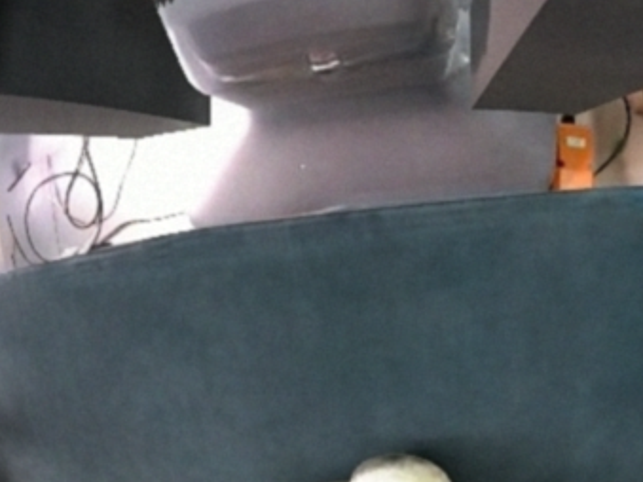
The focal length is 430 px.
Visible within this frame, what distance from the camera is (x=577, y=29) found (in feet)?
0.63

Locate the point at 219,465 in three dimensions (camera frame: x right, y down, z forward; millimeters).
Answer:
(-64, 123, 215)

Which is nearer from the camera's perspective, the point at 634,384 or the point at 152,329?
the point at 634,384

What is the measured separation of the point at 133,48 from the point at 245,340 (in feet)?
1.23

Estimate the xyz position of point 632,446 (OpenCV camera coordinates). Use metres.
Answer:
(0.157, 0.106, 0.158)

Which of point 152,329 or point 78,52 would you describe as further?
point 78,52

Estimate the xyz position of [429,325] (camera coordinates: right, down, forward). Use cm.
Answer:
(4.6, 3.6, 17.5)

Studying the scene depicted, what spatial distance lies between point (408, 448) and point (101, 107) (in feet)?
1.30

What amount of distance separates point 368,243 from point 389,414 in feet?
0.27

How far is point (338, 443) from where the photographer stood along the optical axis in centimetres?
19.4

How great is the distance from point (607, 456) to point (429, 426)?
10.0 cm

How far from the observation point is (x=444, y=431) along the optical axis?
0.592ft

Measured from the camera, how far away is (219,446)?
212mm

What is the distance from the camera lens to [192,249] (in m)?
0.20

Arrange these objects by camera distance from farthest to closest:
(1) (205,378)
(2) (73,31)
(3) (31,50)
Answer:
1. (2) (73,31)
2. (3) (31,50)
3. (1) (205,378)

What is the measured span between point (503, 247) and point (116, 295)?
19.4cm

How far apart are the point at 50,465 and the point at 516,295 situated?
1.156 ft

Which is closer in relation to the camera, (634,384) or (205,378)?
(634,384)

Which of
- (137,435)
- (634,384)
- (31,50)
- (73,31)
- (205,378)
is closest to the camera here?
(634,384)

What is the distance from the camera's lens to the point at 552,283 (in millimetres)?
159

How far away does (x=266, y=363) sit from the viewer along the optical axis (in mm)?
196

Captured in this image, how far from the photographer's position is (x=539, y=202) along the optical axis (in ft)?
0.51

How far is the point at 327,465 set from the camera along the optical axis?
198mm
